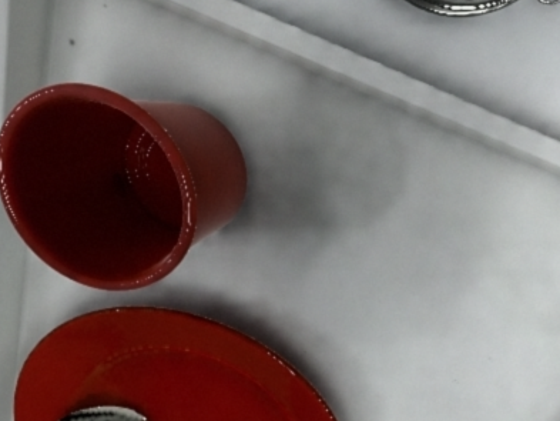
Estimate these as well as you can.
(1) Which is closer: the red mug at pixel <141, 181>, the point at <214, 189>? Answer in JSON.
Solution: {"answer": "point at <214, 189>"}
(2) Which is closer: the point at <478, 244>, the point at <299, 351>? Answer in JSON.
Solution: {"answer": "point at <478, 244>"}
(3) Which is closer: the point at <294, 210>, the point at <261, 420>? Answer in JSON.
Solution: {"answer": "point at <294, 210>"}
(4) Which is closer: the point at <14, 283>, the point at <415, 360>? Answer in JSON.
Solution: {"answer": "point at <415, 360>"}
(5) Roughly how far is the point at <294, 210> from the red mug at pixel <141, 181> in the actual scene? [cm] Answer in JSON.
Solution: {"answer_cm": 9.7}
